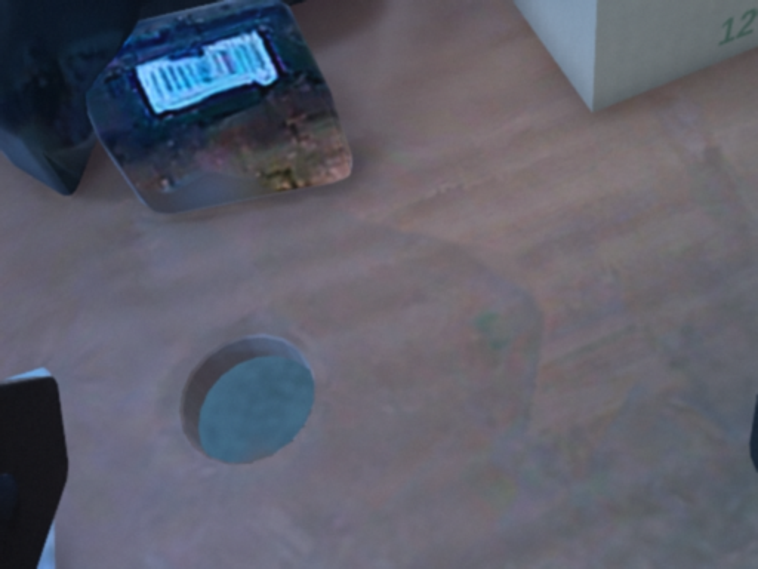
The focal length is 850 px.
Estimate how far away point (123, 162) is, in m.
0.32
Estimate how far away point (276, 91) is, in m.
0.30
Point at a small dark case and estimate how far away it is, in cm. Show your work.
Location: (227, 107)
Endpoints: (96, 134), (325, 81)
Apparent size = sqrt((325 - 96)^2 + (134 - 81)^2) = 235 px
Actual size: about 8.6 cm
Depth = focal length * actual size / apparent size = 850 * 8.6 / 235 = 31.1 cm
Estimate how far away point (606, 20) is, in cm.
29.9
